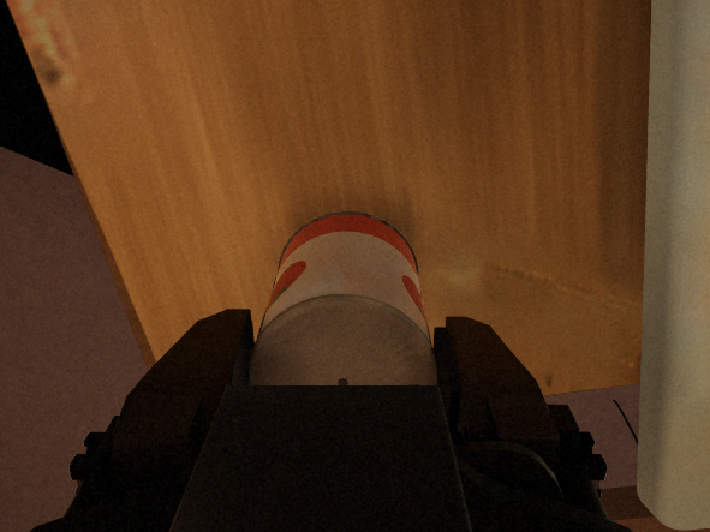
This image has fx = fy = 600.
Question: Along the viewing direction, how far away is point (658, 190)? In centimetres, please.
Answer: 12.5 cm

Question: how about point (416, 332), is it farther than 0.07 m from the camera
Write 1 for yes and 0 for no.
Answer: 1

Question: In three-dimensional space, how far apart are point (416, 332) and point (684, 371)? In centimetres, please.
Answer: 6.3 cm

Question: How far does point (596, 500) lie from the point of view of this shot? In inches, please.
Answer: 4.2 in

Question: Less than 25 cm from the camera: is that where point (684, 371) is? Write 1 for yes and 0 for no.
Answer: 1

